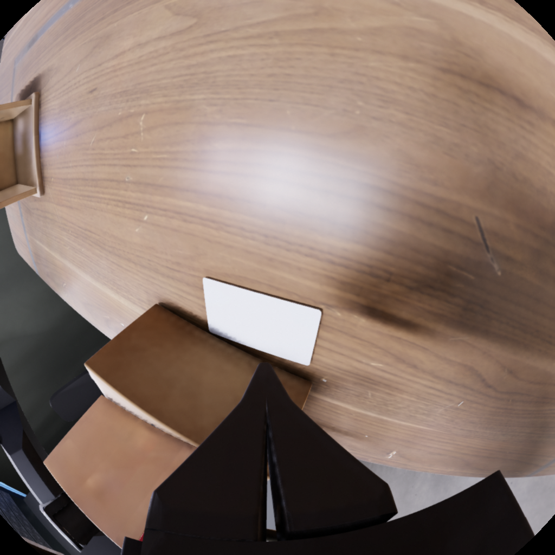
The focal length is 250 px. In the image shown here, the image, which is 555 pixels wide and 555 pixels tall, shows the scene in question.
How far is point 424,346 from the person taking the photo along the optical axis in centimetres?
13.8

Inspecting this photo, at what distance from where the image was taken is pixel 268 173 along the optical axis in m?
0.125

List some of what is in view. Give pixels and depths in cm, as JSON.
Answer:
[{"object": "white card", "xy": [253, 323], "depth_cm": 17.8}]

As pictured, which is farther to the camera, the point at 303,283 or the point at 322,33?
the point at 303,283

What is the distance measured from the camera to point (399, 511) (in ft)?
2.181

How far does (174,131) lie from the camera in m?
0.130

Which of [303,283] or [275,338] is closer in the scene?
[303,283]

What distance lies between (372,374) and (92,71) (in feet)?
1.117

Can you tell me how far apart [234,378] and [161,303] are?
3.90 inches

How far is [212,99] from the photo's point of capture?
0.113 metres

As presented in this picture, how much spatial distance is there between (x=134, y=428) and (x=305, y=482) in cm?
16.8

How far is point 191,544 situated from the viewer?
21 mm

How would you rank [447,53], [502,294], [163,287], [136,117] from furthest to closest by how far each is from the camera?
1. [163,287]
2. [136,117]
3. [502,294]
4. [447,53]

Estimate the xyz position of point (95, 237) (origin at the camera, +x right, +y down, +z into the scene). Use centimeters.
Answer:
(-19.0, -4.2, 21.3)

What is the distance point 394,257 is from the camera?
0.121m

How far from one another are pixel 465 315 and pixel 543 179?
91 mm

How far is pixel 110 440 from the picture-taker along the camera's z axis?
12.8 centimetres

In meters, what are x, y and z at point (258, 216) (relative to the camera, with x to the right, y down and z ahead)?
(-0.011, -0.034, 0.139)
